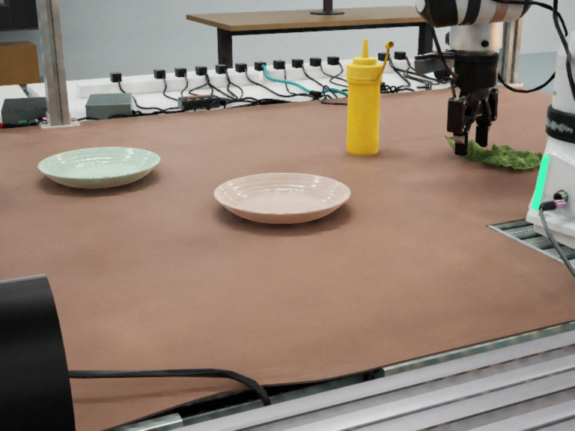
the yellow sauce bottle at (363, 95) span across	0.2 feet.
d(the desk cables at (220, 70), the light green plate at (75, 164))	3.0 feet.
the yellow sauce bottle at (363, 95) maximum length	0.5 feet.
